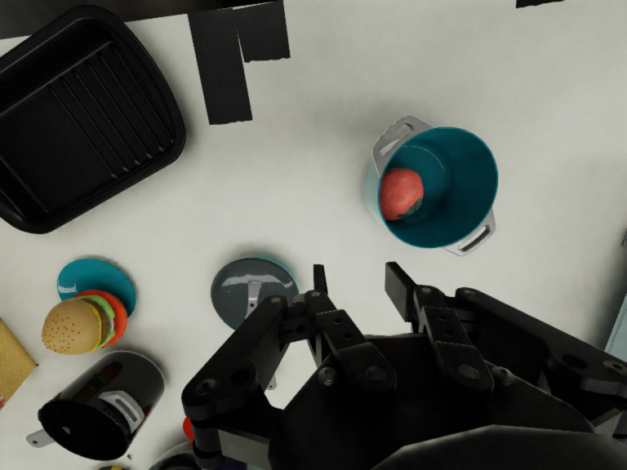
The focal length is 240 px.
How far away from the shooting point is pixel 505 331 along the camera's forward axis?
97 millimetres

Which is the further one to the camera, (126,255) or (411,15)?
(126,255)

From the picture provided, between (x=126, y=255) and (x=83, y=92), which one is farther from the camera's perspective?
(x=126, y=255)

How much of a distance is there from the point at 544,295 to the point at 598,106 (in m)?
0.250

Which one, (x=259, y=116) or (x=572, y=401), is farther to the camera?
(x=259, y=116)

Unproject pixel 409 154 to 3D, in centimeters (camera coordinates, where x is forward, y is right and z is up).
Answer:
(29.3, 11.6, 9.7)

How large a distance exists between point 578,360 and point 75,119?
1.437ft

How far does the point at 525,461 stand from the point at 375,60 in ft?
1.065

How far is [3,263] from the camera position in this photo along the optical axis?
0.326 metres

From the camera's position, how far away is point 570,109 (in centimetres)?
28.5

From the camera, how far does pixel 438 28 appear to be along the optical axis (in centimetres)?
25.9

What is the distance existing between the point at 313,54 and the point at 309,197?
15.4 cm

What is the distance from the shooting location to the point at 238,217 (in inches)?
12.36

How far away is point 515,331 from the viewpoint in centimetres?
9.4

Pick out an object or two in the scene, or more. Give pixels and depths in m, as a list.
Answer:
- toy burger (88, 333): 0.289 m
- black baking tray (80, 95): 0.269 m
- teal pot (469, 174): 0.262 m
- black pot (107, 392): 0.295 m

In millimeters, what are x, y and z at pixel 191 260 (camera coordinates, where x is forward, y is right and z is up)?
(330, -165, -35)

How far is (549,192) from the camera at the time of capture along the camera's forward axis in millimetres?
313

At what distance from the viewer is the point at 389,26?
10.15 inches
